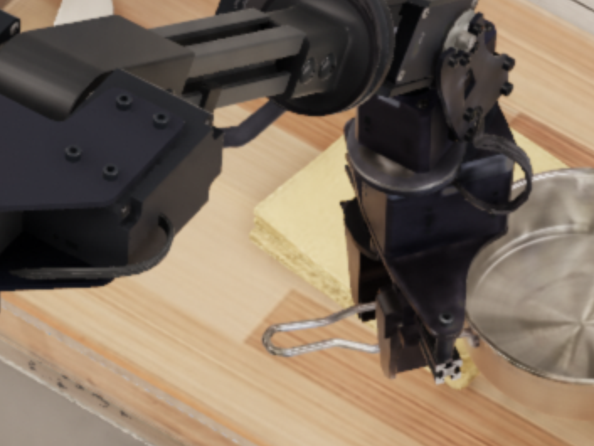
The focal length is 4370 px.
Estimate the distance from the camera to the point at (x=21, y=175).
roughly 116 cm
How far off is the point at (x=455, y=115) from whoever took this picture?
roughly 144 cm
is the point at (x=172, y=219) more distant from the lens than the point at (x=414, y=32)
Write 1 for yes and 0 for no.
0
